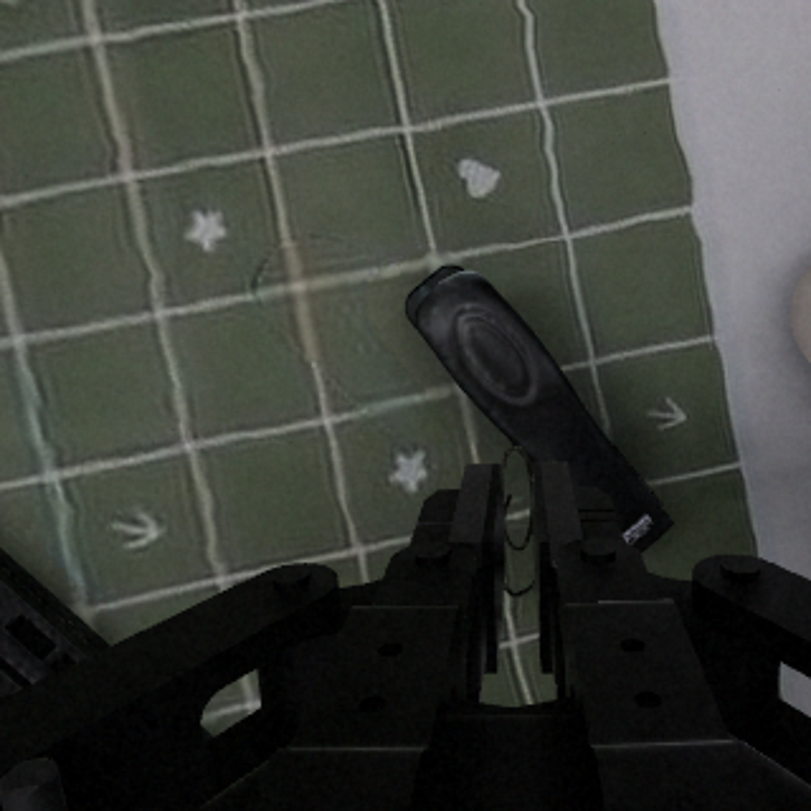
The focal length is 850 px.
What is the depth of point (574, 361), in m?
0.318
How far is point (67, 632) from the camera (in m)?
0.292
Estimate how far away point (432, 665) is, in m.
0.084
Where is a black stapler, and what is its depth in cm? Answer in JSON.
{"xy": [528, 401], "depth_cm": 26.2}
